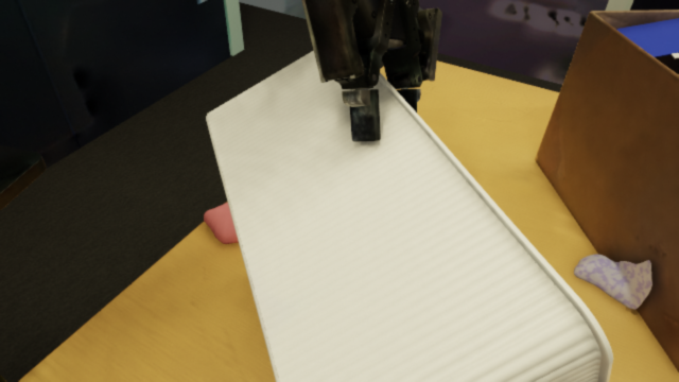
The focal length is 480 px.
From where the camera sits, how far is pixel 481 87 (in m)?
1.05

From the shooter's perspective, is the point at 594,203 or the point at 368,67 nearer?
the point at 368,67

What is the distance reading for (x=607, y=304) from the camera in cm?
61.7

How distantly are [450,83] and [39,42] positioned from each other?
1.56 meters

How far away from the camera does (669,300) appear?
55.3 cm

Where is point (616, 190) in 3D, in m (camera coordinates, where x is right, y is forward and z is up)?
(0.371, 0.635, 0.001)

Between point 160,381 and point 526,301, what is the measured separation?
432 millimetres

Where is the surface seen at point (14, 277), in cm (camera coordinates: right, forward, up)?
(-104.8, 153.2, -27.9)

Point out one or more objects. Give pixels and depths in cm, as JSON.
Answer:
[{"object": "crumpled cloth", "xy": [621, 281], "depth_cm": 61.5}]

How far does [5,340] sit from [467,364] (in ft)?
5.12

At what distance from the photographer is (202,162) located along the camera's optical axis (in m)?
2.02

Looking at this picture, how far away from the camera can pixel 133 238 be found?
66.01 inches

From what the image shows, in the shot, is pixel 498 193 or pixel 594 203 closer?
pixel 594 203

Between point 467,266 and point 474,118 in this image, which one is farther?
point 474,118

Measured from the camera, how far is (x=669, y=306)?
553 mm

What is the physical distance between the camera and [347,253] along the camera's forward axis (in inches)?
11.81

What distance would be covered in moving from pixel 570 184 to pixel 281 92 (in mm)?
517

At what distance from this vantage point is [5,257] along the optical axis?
1.59m
